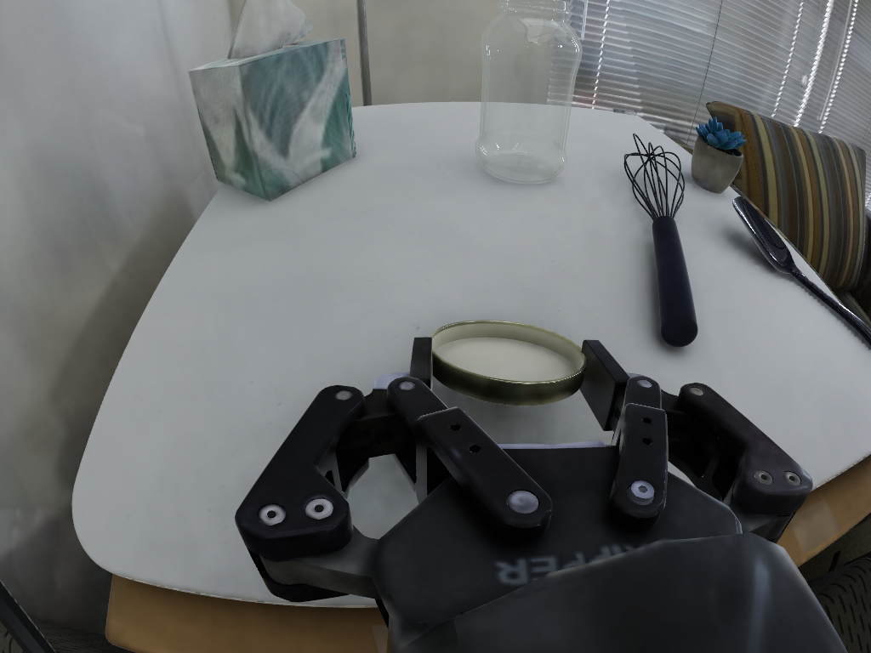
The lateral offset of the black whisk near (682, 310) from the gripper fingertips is 11.1 centimeters to the right.
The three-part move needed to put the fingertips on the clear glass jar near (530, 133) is 4.9 centimeters to the right, 11.0 centimeters up and 19.0 centimeters forward.
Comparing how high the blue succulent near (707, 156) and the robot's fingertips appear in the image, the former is higher.
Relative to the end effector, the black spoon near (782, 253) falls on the right.
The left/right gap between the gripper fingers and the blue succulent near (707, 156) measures 26.6 centimeters to the right.
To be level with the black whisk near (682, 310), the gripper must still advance 3.6 centimeters.
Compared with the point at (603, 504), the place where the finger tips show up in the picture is higher.
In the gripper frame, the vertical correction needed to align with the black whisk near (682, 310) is 0.8 centimeters up.
